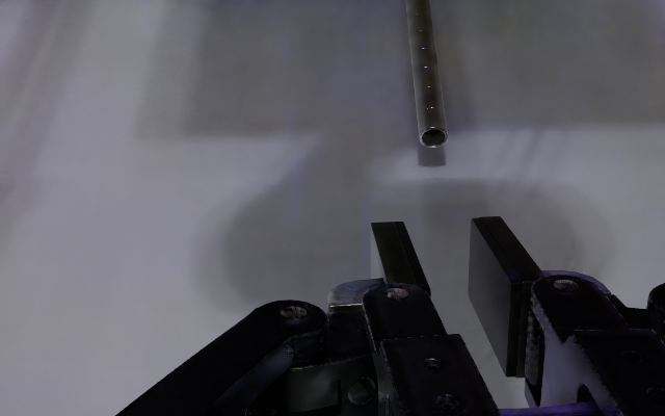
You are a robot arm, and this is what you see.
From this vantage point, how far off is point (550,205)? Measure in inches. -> It's 22.3 in away.
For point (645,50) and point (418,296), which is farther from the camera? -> Point (645,50) is the more distant one.
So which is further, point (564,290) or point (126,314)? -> Looks like point (126,314).
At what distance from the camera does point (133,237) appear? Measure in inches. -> About 22.2 in.
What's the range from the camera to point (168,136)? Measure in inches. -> It's 25.0 in away.
